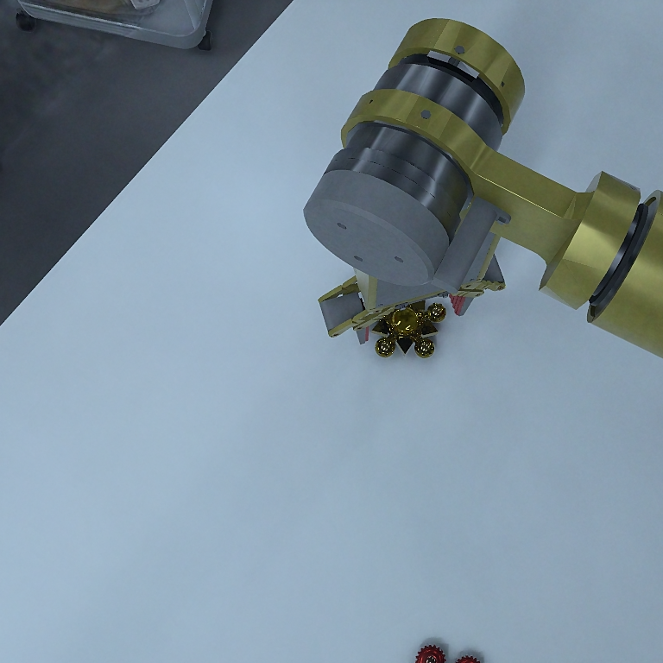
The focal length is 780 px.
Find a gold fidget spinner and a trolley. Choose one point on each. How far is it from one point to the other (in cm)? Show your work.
Gold fidget spinner: pixel (403, 321), depth ≈ 69.4 cm
Trolley: pixel (175, 22), depth ≈ 155.6 cm
Offset in the image plane ≈ 78.5 cm
Depth offset = 155.6 - 69.4 = 86.2 cm
Distance = √(offset in the image plane² + depth offset²) = √(78.5² + 86.2²) = 116.6 cm
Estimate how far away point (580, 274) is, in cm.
32.6
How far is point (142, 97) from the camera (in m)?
1.562
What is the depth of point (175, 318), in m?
0.688
